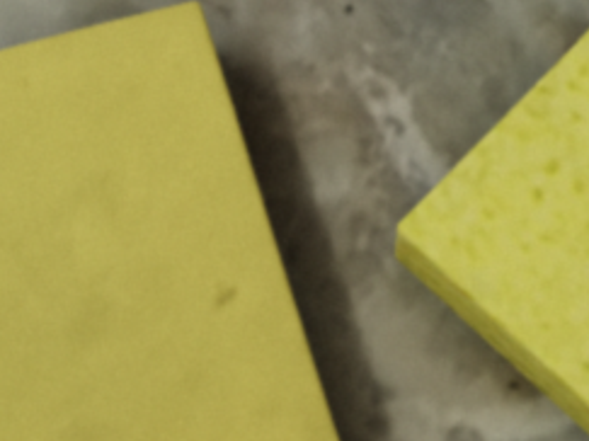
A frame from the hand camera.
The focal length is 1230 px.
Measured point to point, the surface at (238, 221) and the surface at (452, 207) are 1.3 in apart.
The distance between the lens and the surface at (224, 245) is 7.3 in.
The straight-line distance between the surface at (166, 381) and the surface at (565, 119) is 2.9 in.
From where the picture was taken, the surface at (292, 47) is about 8.6 in away.
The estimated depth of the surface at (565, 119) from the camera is 7.7 in.
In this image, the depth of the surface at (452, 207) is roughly 7.5 in.
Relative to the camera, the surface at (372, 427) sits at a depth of 7.8 in.
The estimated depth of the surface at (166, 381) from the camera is 7.0 in.
